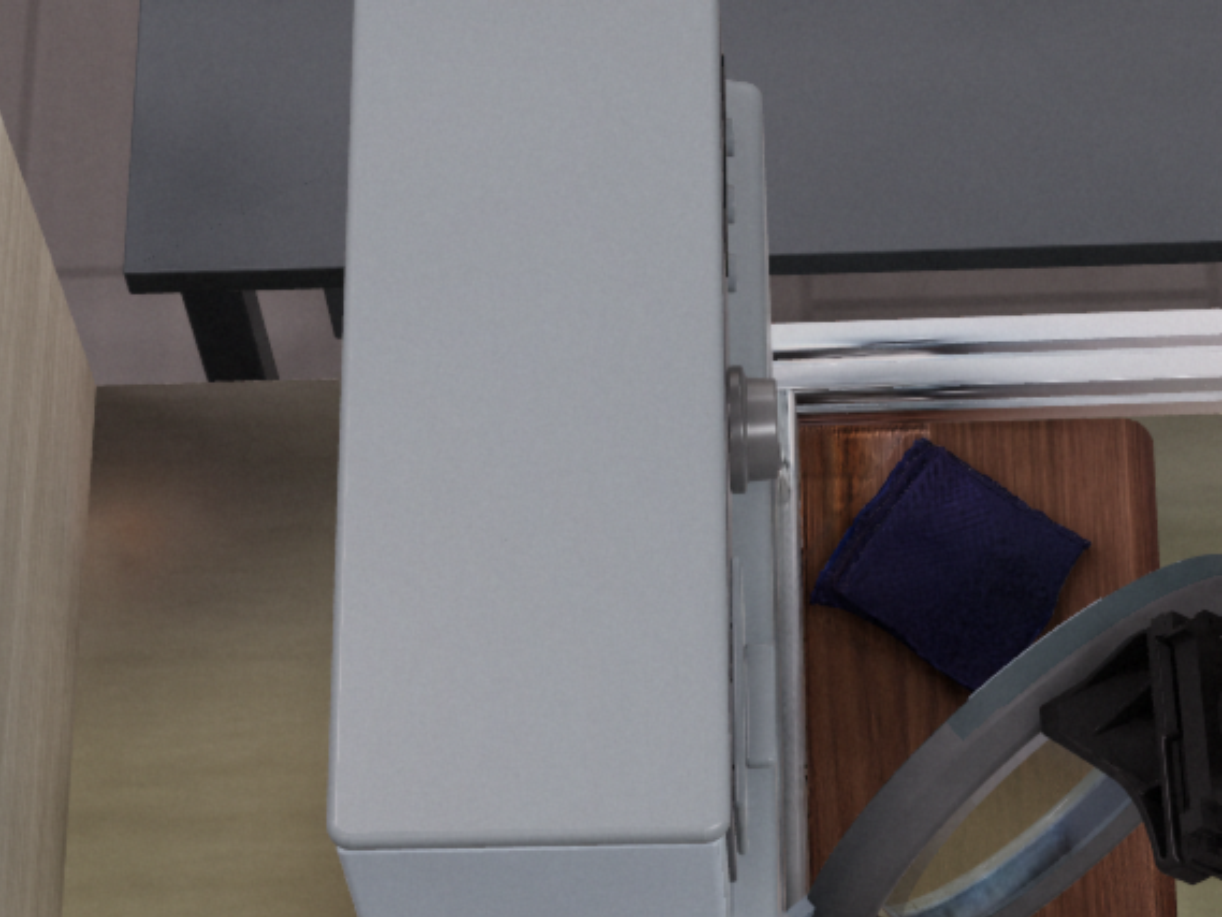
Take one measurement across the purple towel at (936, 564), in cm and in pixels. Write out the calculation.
True span: about 11.0 cm
Edge pixels: (857, 513), (1041, 631)
Apparent span = sqrt((1041 - 857)^2 + (631 - 513)^2) = 219 px
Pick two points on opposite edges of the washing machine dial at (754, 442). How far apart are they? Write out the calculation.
True span: about 3.9 cm
Edge pixels: (754, 377), (754, 480)
Apparent span = 480 - 377 = 103 px
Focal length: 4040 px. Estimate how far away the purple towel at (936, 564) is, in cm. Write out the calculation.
Distance from the camera = focal length * true span / apparent span = 4040 * 11.0 / 219 = 202.9 cm
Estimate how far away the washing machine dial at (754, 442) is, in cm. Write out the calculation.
Distance from the camera = focal length * true span / apparent span = 4040 * 3.9 / 103 = 153.0 cm
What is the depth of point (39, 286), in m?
2.063
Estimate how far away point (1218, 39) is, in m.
2.266
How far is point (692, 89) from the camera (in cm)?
155.7
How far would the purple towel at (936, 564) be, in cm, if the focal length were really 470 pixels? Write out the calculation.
Distance from the camera = focal length * true span / apparent span = 470 * 11.0 / 219 = 23.6 cm
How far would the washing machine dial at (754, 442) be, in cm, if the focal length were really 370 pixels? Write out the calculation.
Distance from the camera = focal length * true span / apparent span = 370 * 3.9 / 103 = 14.0 cm
